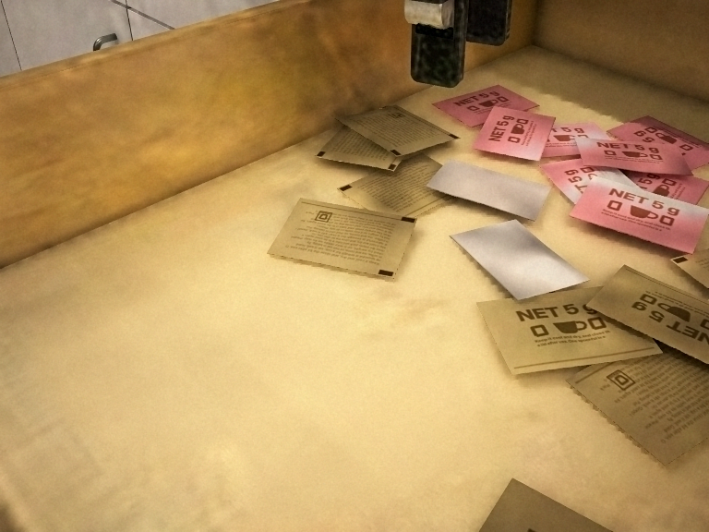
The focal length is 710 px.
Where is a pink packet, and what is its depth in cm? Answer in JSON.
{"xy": [523, 140], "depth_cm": 41.3}
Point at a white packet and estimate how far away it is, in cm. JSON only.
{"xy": [520, 200], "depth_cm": 36.5}
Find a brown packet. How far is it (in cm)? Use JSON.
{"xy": [654, 307], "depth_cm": 29.6}
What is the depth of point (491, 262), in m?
0.324
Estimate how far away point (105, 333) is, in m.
0.292
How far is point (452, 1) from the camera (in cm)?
27.2
